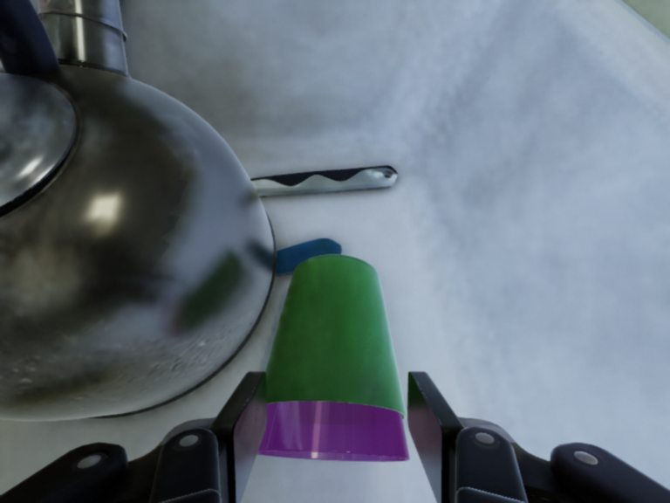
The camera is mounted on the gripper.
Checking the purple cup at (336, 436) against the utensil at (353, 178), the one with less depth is the purple cup.
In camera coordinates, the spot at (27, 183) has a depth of 10.7cm.
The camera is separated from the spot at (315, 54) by 22.7cm.
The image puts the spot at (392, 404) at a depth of 14.1cm.
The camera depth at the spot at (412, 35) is 22.2cm.
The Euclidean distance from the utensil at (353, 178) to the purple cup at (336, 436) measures 20.5cm.
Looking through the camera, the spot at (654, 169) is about 11.6cm away.
